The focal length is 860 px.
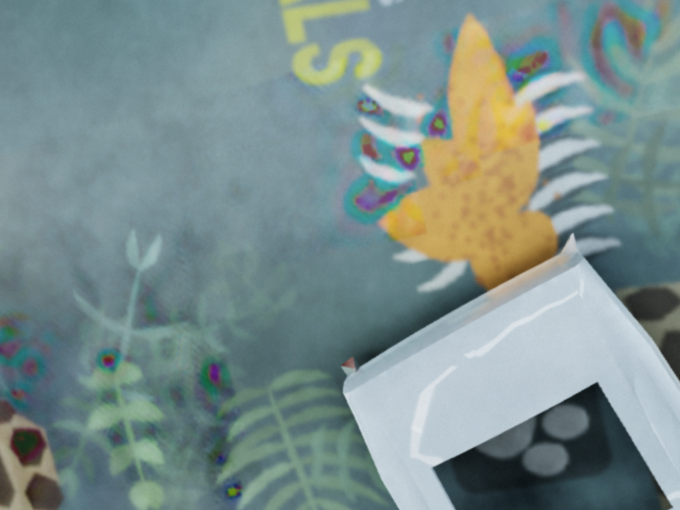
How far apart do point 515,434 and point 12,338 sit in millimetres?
103

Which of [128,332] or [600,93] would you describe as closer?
[600,93]

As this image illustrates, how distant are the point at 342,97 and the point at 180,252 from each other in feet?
0.144

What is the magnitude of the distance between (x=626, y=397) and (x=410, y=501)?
40 mm

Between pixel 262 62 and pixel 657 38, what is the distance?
0.069 metres

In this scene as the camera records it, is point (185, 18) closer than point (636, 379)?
No

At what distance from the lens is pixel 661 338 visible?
15.8 centimetres

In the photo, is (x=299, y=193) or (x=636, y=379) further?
(x=299, y=193)

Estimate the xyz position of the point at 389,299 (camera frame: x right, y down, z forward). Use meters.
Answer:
(0.009, 0.008, 0.164)

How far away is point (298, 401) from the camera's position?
17.0cm

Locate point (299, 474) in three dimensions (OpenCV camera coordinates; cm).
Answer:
(-0.8, 4.3, 17.2)

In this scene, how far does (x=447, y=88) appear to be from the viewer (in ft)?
0.514

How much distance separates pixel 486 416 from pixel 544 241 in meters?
0.036

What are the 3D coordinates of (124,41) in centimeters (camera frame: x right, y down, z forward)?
(-4.2, -4.1, 16.4)

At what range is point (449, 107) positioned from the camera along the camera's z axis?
157 mm

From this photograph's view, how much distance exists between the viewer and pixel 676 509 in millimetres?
132

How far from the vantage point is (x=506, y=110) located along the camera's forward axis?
0.511 ft

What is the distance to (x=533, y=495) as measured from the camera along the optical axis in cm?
16.6

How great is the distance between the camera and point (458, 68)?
0.512 feet

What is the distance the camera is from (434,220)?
0.527ft

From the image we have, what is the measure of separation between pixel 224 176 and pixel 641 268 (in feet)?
0.256
